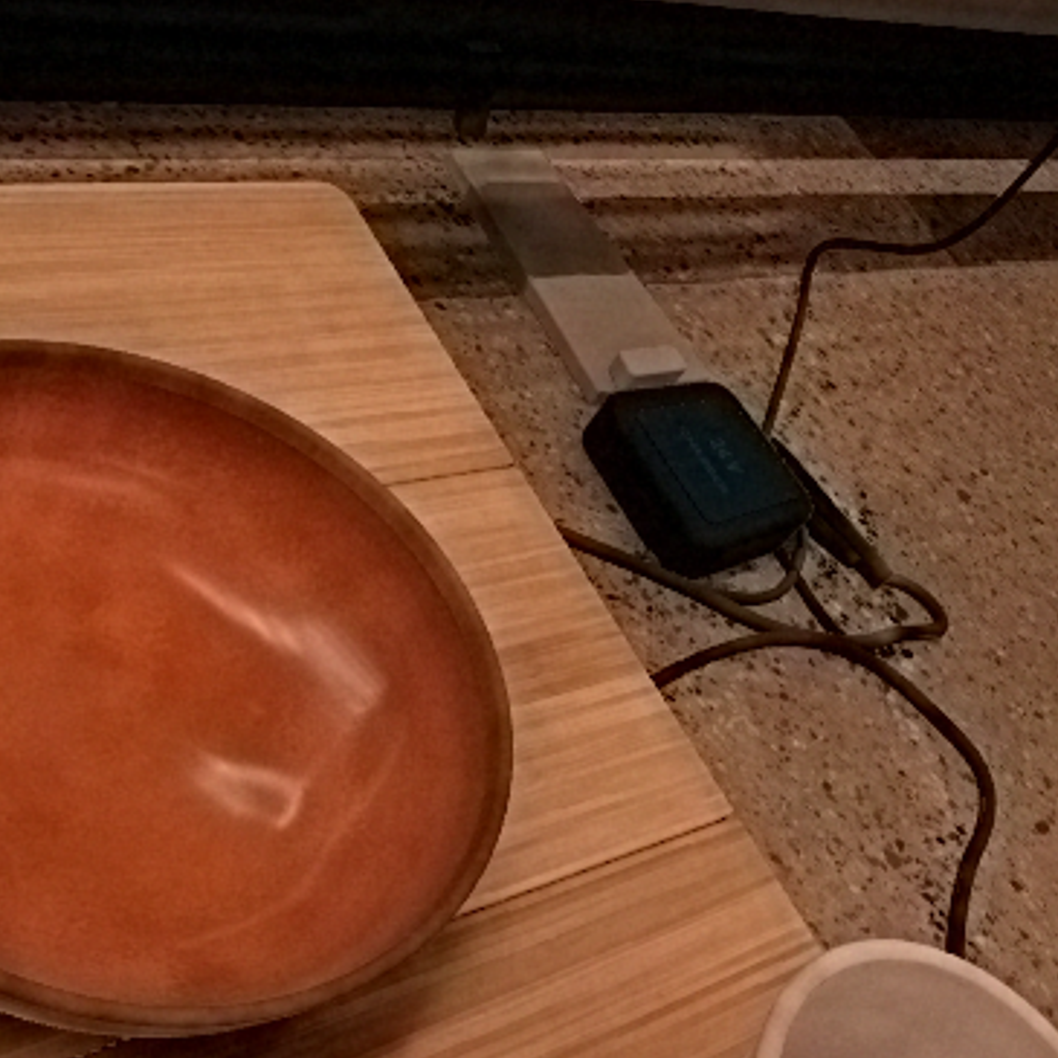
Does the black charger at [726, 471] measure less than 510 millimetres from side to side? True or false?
True
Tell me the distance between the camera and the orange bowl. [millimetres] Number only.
490
